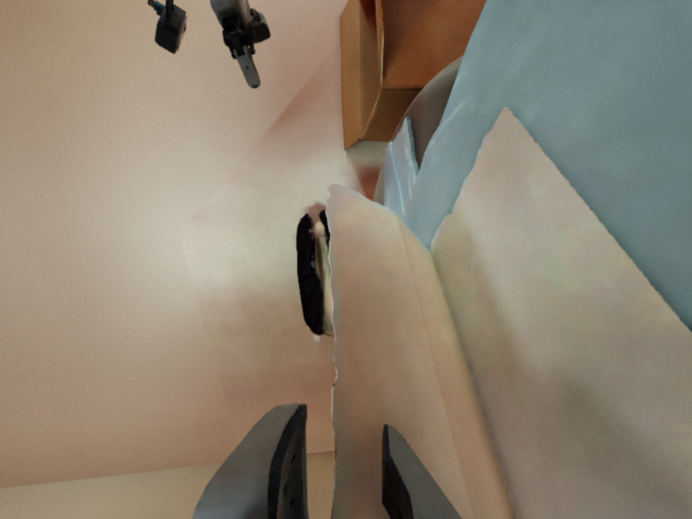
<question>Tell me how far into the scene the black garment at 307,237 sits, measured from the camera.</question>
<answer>The black garment at 307,237 sits 60.4 cm from the camera.</answer>
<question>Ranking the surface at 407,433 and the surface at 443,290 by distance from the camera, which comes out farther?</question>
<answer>Comparing how far the surface at 407,433 and the surface at 443,290 are from the camera, the farther is the surface at 443,290.</answer>
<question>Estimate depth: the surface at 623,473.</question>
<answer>Relative to the camera, the surface at 623,473 sits at a depth of 10.7 cm.</answer>
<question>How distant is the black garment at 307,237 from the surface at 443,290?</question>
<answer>The distance of the surface at 443,290 from the black garment at 307,237 is about 39.9 cm.</answer>
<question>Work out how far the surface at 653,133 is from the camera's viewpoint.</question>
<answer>In this image, the depth of the surface at 653,133 is roughly 9.6 cm.</answer>
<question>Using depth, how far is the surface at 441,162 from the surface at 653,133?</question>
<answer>The 3D distance between the surface at 441,162 and the surface at 653,133 comes to 16.3 cm.</answer>
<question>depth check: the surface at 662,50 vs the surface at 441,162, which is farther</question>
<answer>Between the surface at 662,50 and the surface at 441,162, the object deeper in the scene is the surface at 441,162.</answer>
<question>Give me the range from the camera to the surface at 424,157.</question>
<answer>In this image, the depth of the surface at 424,157 is roughly 28.9 cm.</answer>
